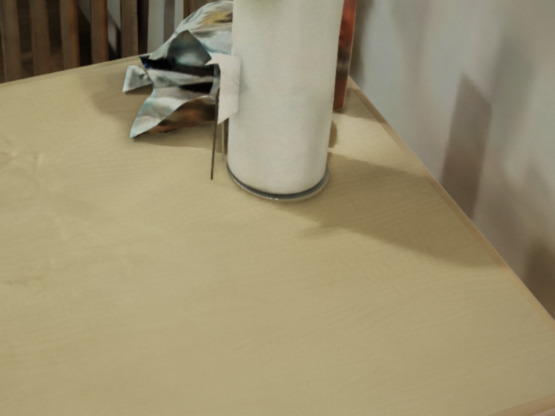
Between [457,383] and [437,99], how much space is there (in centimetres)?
54.7

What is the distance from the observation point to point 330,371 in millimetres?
1691

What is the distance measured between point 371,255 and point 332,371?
199 millimetres

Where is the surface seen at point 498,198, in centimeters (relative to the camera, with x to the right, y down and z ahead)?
(28.9, -1.2, 203.0)

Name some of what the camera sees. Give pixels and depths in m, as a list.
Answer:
- white paper towel roll (274, 92): 1.792 m

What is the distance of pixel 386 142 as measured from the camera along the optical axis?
6.587 ft

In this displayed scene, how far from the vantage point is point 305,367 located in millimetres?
1692

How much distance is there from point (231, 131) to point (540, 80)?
378 mm

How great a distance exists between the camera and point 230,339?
171.6 centimetres

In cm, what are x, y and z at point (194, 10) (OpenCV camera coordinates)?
(-12.4, -29.5, 231.9)

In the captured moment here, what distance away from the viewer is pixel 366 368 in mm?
1699

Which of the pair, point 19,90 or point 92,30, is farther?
point 92,30

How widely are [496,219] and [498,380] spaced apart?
39.0cm

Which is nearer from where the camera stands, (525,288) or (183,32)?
(525,288)

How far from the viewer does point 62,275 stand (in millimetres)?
1771

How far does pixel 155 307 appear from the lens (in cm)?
174.4

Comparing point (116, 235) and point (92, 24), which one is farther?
point (92, 24)

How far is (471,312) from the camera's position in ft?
5.841
